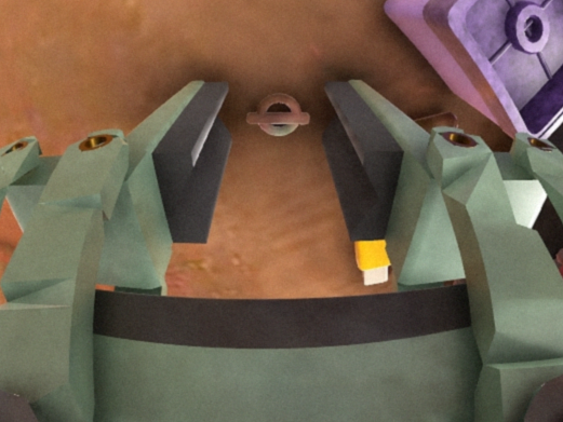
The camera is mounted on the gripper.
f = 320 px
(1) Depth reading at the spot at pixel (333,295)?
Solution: 16.2 cm
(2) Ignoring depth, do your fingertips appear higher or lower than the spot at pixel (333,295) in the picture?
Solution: higher
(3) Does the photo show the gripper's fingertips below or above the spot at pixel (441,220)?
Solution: above
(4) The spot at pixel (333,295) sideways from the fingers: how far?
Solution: 2.8 cm right
